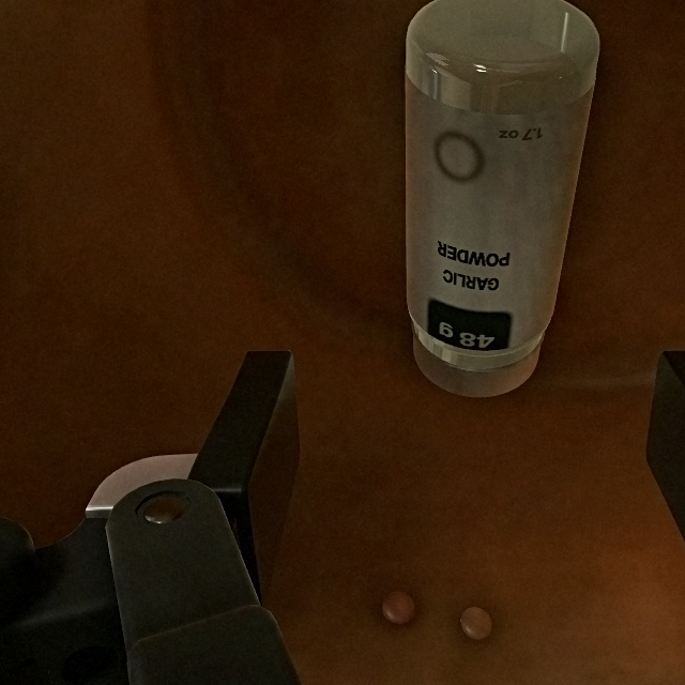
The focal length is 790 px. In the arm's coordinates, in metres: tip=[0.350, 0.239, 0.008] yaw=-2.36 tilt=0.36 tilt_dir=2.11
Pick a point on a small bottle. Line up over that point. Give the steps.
Small bottle: at (474, 137)
Going straight down, the gripper lands at: (486, 174)
Error right in the picture ≈ -0.003 m
Error up in the picture ≈ 0.008 m
Picture right, in the arm's axes = (cos(yaw), sin(yaw)) = (cos(-2.36), sin(-2.36)) = (-0.710, -0.704)
Picture up, in the arm's axes = (-sin(yaw), cos(yaw)) = (0.704, -0.710)
Move = error right × picture right + error up × picture up = -0.003 × (-0.710, -0.704) + 0.008 × (0.704, -0.710) = (0.008, -0.004) m
Goal = tip + move = (0.350, 0.239) + (0.008, -0.004) = (0.358, 0.235) m
Length of the move = √(0.008² + (-0.004)²) = 0.009 m
Already lined up (within 0.02 m)? 0.009 < 0.02, so yes
